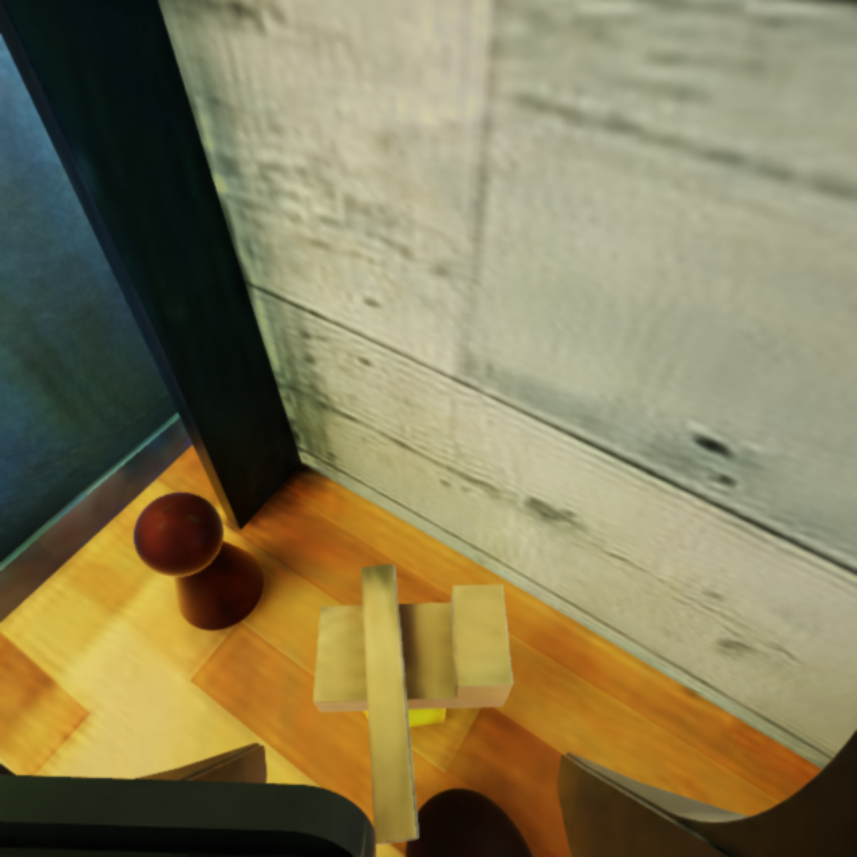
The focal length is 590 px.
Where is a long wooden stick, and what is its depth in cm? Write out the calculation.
Location: (398, 777)
Opposite edges: (368, 705), (407, 702)
Apparent size = sqrt((407 - 368)^2 + (705 - 702)^2) = 39 px
Real size ≈ 1.0 cm
Depth = focal length * real size / apparent size = 590 * 1.0 / 39 = 15.1 cm
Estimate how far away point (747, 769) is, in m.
0.22
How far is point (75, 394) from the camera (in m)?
0.32
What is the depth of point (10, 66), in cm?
24.4
